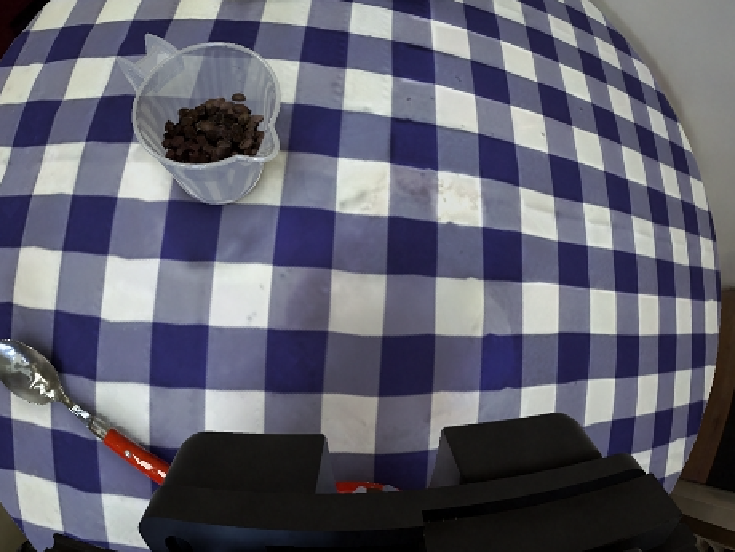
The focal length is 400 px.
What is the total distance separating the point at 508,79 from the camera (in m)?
0.347

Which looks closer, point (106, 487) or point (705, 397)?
point (106, 487)

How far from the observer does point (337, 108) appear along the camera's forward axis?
0.297 m

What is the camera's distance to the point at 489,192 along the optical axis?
1.046ft

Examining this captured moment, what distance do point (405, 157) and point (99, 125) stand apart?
0.250 metres

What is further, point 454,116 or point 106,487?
point 454,116

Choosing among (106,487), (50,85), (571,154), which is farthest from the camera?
(571,154)

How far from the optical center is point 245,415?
0.249 meters

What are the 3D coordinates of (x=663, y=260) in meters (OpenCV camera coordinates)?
(0.344, -0.019, 0.370)

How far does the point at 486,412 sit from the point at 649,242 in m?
0.277

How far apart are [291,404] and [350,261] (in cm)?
10.8

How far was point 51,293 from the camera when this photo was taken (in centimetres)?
22.5

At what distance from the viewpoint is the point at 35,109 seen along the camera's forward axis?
0.770 feet

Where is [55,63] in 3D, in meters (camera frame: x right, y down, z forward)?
(-0.283, -0.193, 0.242)

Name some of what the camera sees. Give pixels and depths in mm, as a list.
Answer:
- translucent container (154, 74): 183 mm
- spoon (32, 386): 207 mm

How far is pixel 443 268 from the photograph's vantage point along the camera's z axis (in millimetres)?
298

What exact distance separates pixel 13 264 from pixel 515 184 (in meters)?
0.423

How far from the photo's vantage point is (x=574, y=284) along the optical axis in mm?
329
